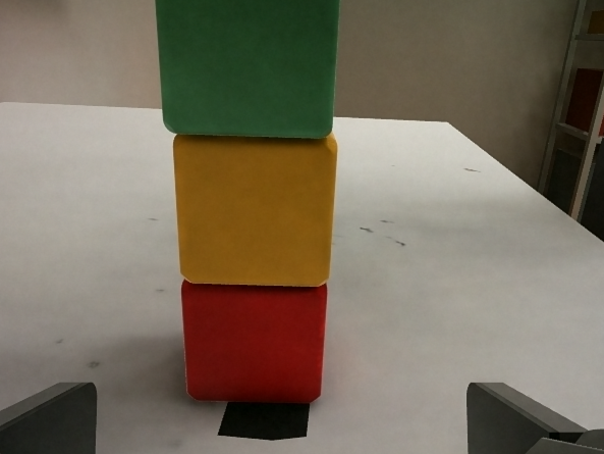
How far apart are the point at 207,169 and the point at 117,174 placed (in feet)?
1.10

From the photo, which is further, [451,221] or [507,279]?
[451,221]

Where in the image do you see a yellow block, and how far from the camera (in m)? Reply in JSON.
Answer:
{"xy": [240, 217], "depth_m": 0.147}

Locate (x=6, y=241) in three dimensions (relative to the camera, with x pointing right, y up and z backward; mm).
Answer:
(-181, -9, -299)

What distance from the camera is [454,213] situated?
14.90 inches

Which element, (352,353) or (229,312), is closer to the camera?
(229,312)

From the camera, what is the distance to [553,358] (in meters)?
0.21

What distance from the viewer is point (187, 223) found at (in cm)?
14.7

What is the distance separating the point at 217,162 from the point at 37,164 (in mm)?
403

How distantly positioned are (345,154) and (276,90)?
0.43m

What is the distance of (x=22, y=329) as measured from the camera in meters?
0.21

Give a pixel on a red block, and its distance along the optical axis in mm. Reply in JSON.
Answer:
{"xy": [259, 363], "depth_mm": 168}

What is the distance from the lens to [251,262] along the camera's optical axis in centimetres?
15.2

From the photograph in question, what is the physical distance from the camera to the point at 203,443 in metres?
0.16

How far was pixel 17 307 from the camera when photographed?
229 mm

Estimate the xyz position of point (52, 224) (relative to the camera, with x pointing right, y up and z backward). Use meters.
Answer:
(-0.167, 0.001, -0.326)

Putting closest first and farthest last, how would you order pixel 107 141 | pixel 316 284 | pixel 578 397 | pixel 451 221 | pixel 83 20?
pixel 316 284, pixel 578 397, pixel 451 221, pixel 107 141, pixel 83 20

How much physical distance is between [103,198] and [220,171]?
0.899 ft

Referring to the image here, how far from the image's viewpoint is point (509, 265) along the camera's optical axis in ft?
0.96
